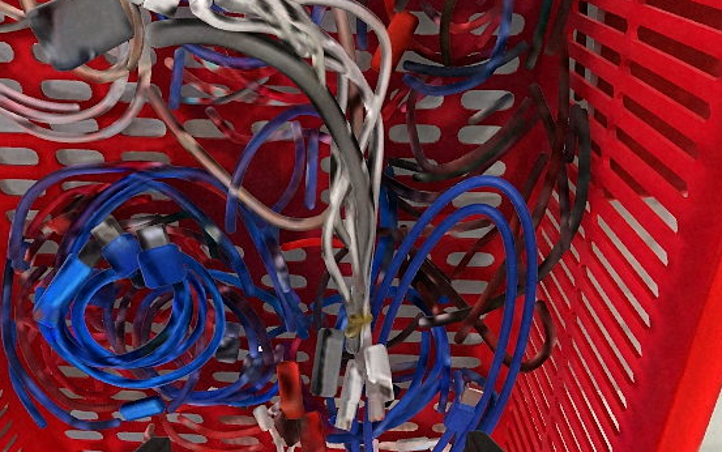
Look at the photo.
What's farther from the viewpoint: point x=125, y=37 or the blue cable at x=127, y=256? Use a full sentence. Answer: As for point x=125, y=37 and the blue cable at x=127, y=256, the farther away is the blue cable at x=127, y=256.
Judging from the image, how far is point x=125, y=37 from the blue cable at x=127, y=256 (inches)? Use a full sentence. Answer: The distance separating point x=125, y=37 and the blue cable at x=127, y=256 is roughly 2.9 in.
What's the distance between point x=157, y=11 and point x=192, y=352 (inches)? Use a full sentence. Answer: The segment joining point x=157, y=11 and point x=192, y=352 has a length of 6.6 in.
